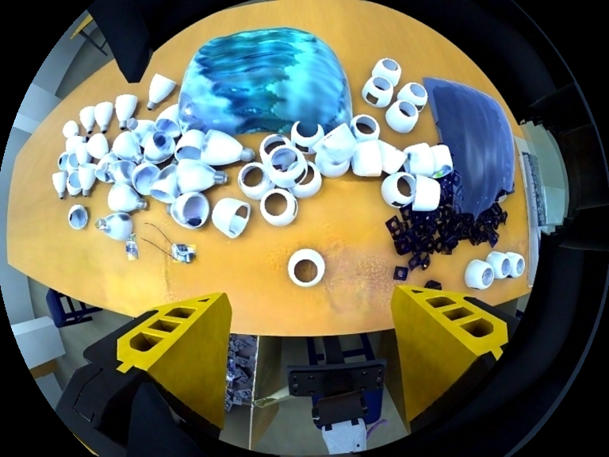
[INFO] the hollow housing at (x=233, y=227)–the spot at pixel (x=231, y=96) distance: 24.2 centimetres
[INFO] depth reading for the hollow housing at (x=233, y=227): 38.9 centimetres
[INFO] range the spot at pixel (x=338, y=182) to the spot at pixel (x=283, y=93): 19.1 centimetres
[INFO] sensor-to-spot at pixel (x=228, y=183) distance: 40.0 centimetres
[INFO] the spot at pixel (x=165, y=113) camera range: 34.0 centimetres
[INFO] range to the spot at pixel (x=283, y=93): 30.3 centimetres
